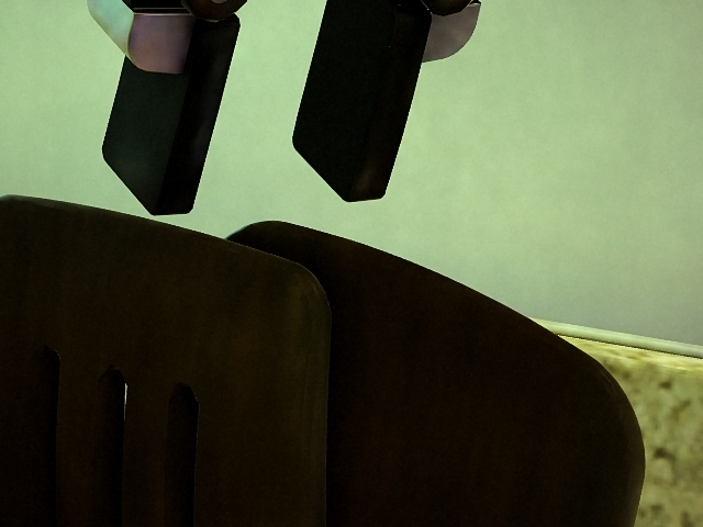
Question: Give me the range from the camera to the dark slotted wooden turner at pixel (261, 396). Reply in plain English.
Answer: 39.9 cm or so.

Question: Next, the distance between the surface at (655, 413) and the dark slotted wooden turner at pixel (261, 396). Reply in plain English.
Answer: I get 69.2 cm.

Question: Can you measure the surface at (363, 67) to the surface at (261, 20)? Reply in plain English.
Answer: Straight line: 63.0 cm.

Question: nearer the camera? the surface at (363, 67) or the surface at (668, 79)
Reply in plain English.
Answer: The surface at (363, 67) is nearer.

Question: Kindly provide the distance between the surface at (40, 395) and the surface at (457, 172). Reply in plain English.
Answer: 69.0 cm or so.

Question: Need to know if the surface at (40, 395) is further from the camera than the surface at (655, 413). Return a boolean.
Answer: False

